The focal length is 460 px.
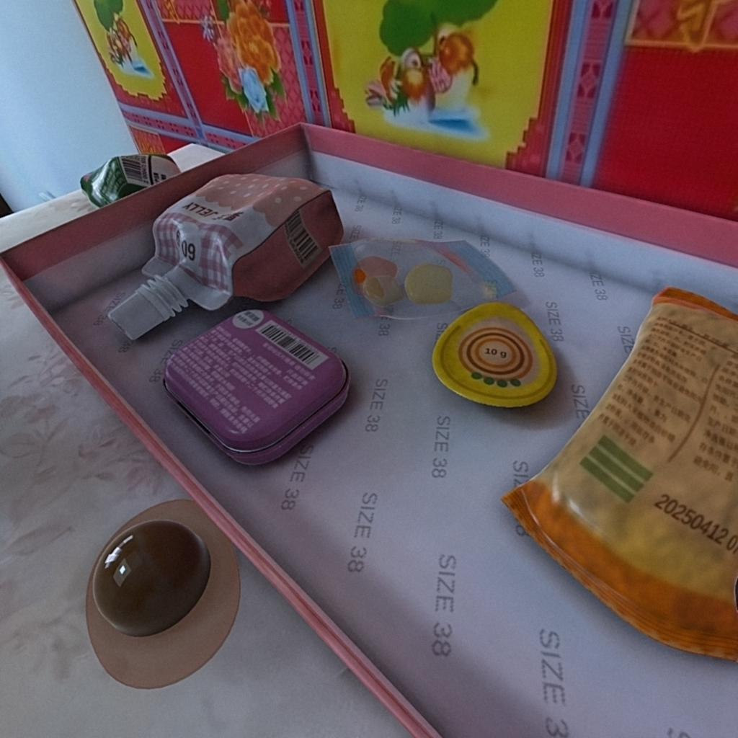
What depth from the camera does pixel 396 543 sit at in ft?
0.40

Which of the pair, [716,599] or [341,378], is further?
[341,378]

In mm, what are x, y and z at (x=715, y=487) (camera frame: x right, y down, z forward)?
(76, 26, 101)

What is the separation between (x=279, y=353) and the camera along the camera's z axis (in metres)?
0.16

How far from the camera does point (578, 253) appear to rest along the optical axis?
19.5 cm

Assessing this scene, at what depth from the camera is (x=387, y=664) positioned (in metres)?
0.10

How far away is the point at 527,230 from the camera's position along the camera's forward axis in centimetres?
20.6

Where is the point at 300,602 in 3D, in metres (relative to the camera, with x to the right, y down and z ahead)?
(-0.012, 0.043, 0.084)

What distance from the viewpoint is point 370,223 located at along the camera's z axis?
0.24 meters

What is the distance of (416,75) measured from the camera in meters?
0.20

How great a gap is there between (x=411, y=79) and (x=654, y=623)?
0.22m

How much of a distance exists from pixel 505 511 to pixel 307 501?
55 mm

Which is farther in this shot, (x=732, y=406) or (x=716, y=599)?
(x=732, y=406)

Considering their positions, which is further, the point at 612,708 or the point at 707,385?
the point at 707,385

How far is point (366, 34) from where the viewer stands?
0.693 ft

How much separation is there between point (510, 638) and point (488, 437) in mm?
55

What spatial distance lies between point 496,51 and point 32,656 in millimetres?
240
